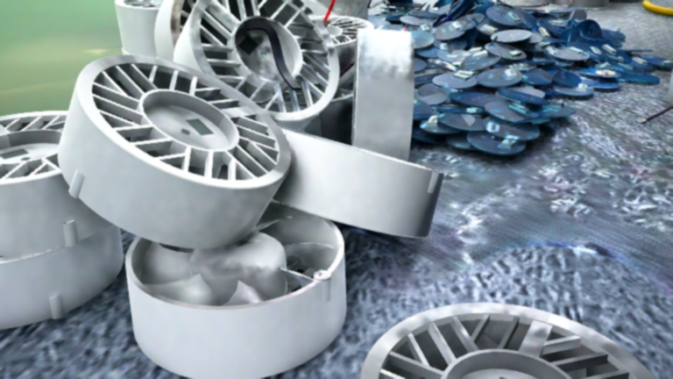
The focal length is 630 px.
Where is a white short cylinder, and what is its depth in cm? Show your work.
Location: (113, 140)
Edge pixels: (67, 112), (274, 195)
Size in the image = √((274 - 67)² + (195 - 112)²) = 223 px
Real size ≈ 6.9 cm
Depth = focal length × real size / size in the image = 630 × 6.9 / 223 = 19.5 cm
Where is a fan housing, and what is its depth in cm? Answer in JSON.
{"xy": [379, 185], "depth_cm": 22.8}
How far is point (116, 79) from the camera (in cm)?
22.9
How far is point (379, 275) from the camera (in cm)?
24.9
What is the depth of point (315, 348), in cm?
20.4
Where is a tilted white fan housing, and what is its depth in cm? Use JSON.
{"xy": [381, 62], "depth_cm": 29.4}
